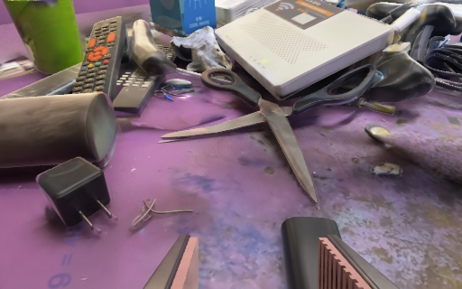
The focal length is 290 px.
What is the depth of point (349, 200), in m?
0.217
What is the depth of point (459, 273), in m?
0.173
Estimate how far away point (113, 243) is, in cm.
18.5
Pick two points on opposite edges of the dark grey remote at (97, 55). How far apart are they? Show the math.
Real span: about 4.7 cm
Edges: (84, 52), (120, 60)
Span in pixels = sqrt((120 - 84)^2 + (60 - 52)^2) = 37 px
